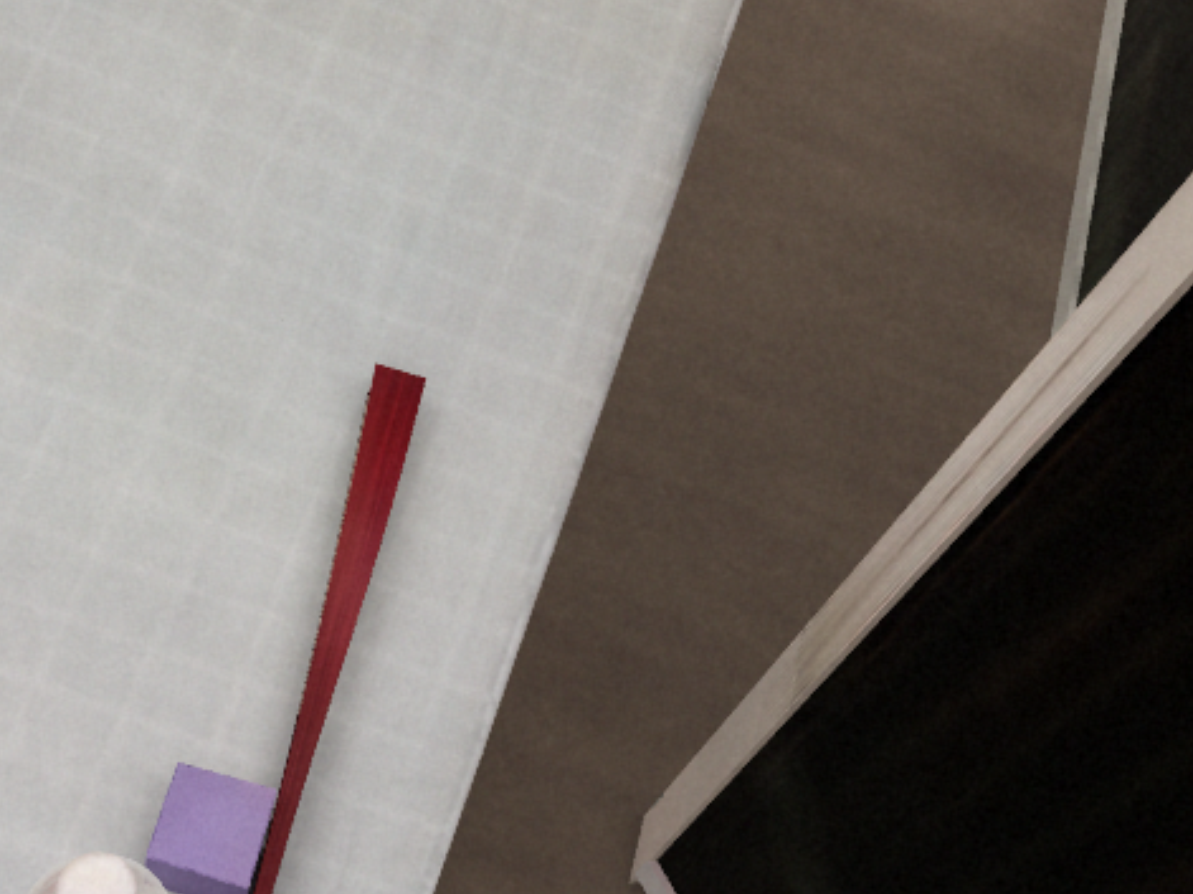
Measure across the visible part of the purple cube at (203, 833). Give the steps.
Physical size ≈ 5.2 cm
Endpoints: (157, 820), (260, 851)
Size in pixels = sqrt((260 - 157)^2 + (851 - 820)^2) = 108 px
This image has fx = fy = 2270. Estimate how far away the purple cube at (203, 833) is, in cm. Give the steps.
Distance from the camera = focal length * physical size / size in pixels = 2270 * 5.2 / 108 = 109.3 cm
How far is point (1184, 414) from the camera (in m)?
1.06
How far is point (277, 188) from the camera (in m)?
1.30
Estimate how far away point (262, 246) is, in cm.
128.7
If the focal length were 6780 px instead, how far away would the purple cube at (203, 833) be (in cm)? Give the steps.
Distance from the camera = focal length * physical size / size in pixels = 6780 * 5.2 / 108 = 326.4 cm
